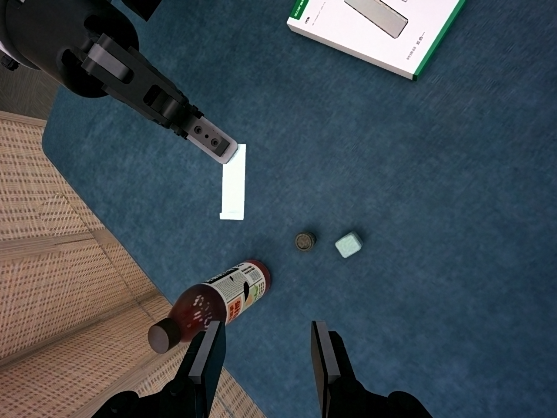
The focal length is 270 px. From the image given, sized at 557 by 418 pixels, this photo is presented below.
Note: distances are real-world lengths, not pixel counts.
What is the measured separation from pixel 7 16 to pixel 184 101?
0.423 feet

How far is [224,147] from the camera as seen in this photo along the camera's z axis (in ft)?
0.696

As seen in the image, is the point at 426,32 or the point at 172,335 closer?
the point at 172,335

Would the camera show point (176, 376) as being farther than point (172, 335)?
No

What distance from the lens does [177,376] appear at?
0.110 meters

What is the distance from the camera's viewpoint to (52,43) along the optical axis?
18.2 centimetres

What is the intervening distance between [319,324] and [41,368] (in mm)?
1240

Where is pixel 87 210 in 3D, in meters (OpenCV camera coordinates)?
(-0.736, 0.004, 1.024)

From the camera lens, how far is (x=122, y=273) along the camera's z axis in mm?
1224

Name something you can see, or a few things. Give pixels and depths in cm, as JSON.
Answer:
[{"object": "brown bottle", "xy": [224, 294], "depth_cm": 33.0}]

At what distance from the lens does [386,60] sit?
332mm

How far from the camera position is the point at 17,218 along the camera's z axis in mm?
833

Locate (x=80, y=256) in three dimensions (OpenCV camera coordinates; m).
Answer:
(-0.738, 0.178, 0.994)

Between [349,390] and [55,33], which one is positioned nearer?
[349,390]

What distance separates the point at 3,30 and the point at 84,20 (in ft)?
0.206

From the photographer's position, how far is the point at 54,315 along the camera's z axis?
1025 millimetres

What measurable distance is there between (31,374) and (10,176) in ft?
2.158

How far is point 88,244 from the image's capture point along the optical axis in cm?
99.3
